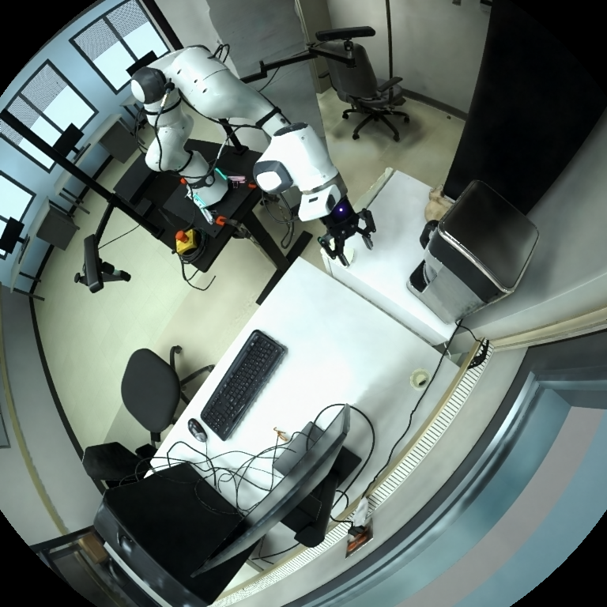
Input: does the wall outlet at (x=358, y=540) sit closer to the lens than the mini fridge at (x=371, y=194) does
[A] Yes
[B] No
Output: [A] Yes
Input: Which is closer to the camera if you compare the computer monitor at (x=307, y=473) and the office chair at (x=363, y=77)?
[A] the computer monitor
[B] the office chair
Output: [A] the computer monitor
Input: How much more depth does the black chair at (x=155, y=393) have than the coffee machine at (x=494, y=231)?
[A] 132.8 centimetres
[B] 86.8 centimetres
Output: [B] 86.8 centimetres
